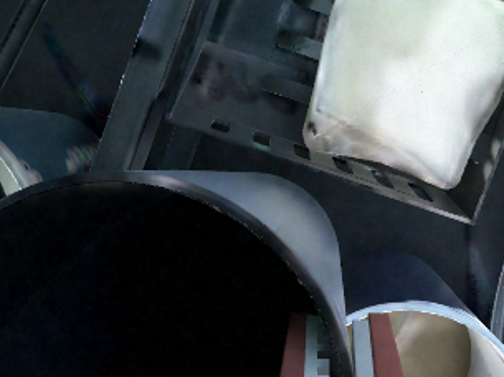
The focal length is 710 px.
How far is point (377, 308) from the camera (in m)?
0.216
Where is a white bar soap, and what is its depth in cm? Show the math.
Pixel: (399, 75)
Endpoints: (322, 47), (500, 99)
Span in the image = sqrt((500 - 322)**2 + (99 - 47)**2) = 185 px
Real span ~ 5.4 cm
Depth = focal length * real span / span in the image = 710 * 5.4 / 185 = 20.7 cm
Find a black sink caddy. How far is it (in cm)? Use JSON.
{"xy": [242, 9], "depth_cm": 22.0}
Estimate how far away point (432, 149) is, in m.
0.210
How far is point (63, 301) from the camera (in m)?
0.172
